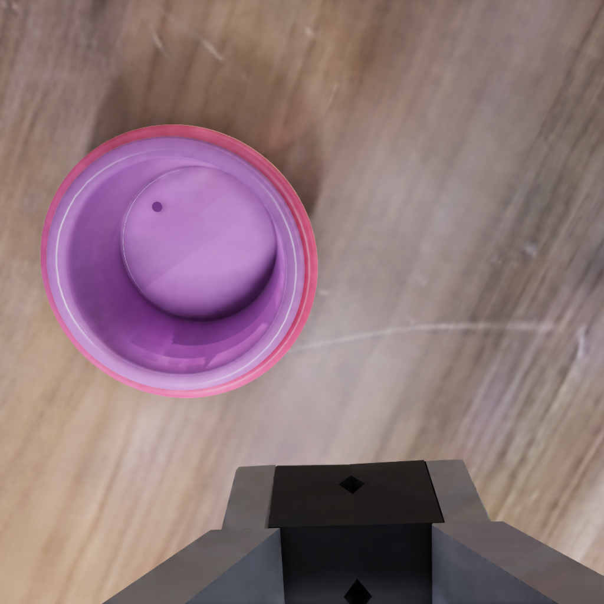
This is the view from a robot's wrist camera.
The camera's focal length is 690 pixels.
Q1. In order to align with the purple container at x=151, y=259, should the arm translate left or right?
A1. I'd say left.

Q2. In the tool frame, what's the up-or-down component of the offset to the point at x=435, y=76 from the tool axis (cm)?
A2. Jog 6.4cm up.

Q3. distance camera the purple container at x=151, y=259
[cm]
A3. Roughly 20.1cm from the viewpoint.

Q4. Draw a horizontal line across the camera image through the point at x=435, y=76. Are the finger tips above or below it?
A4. In the camera image, the finger tips are below the point at x=435, y=76.

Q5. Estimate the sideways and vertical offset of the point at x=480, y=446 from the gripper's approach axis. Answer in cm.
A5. You'd move 4.9cm right and 5.2cm down.

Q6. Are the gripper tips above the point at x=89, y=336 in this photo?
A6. No.

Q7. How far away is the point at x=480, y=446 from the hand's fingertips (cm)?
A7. 14.5cm in a straight line.

